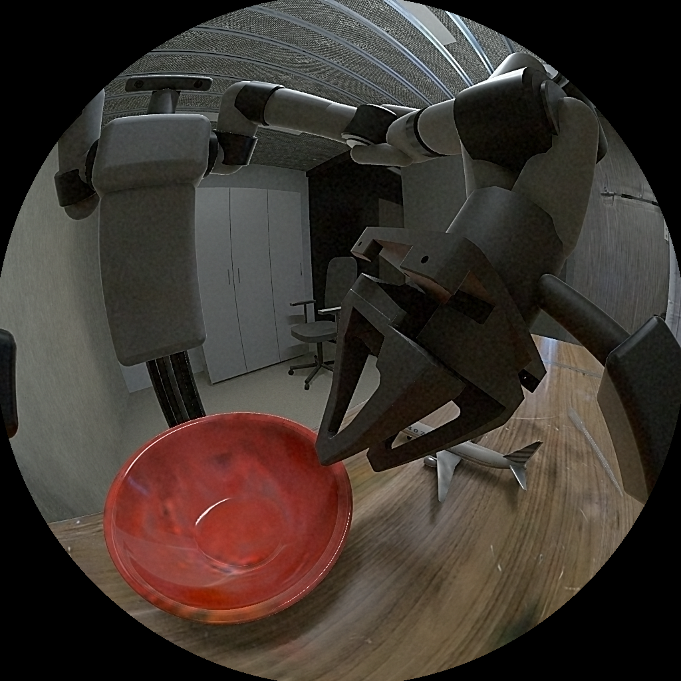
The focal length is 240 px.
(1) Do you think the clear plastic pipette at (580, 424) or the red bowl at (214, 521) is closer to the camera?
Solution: The red bowl.
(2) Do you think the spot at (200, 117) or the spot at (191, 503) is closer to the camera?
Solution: The spot at (191, 503).
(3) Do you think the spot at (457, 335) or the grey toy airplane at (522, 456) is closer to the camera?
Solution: The spot at (457, 335).
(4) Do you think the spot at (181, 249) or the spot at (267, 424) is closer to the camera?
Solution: The spot at (267, 424).
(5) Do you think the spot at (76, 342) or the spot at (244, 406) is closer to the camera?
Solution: The spot at (76, 342).
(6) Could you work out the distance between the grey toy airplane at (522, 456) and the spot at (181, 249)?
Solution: 48.4 cm.
